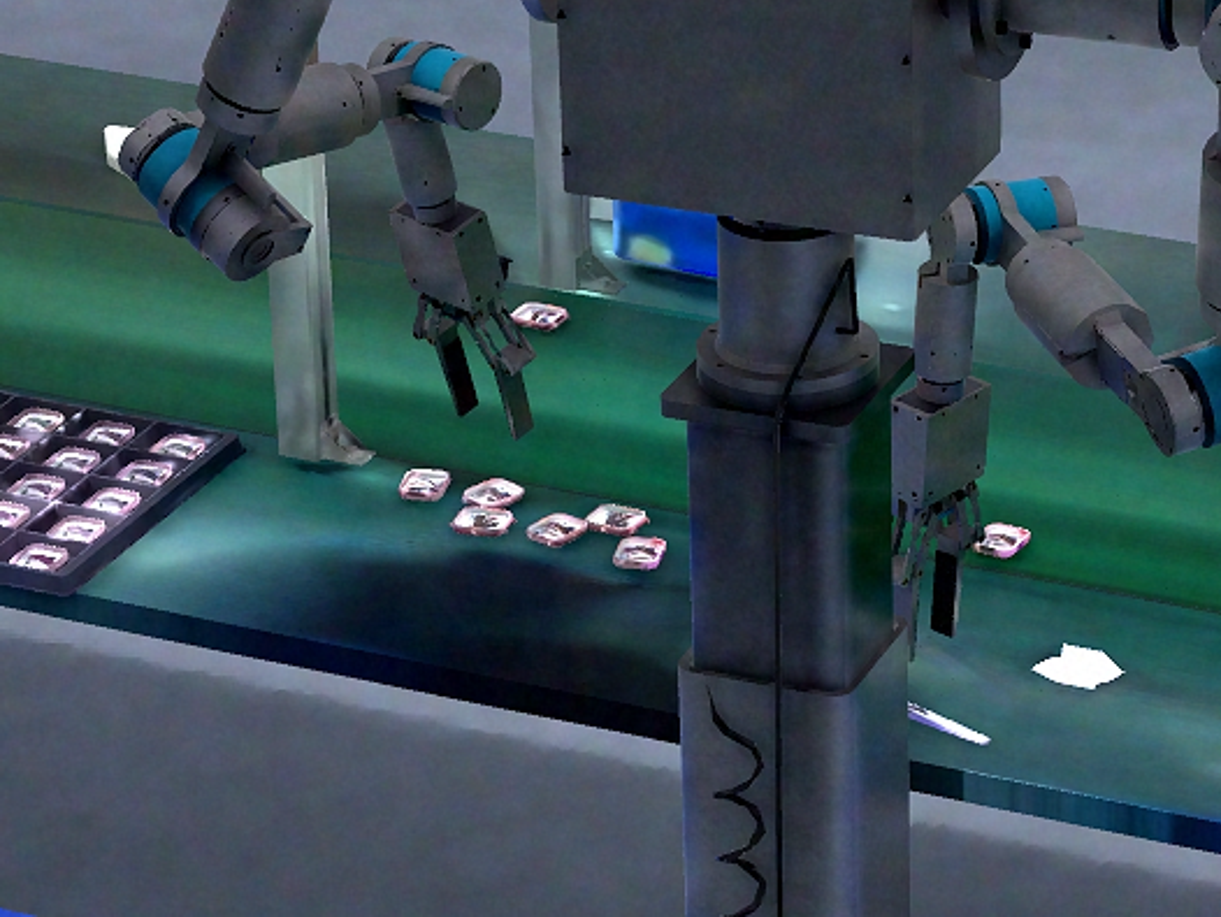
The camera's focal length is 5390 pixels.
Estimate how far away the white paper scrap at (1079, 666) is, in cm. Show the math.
True size ≈ 6.5 cm
Edge pixels: (1044, 659), (1119, 675)
Size in the image = sqrt((1119 - 1044)^2 + (675 - 659)^2) = 77 px
Distance from the camera = focal length * true size / size in the image = 5390 * 6.5 / 77 = 455.0 cm
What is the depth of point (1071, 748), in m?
4.275
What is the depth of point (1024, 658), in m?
4.416
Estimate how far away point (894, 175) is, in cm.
377.0
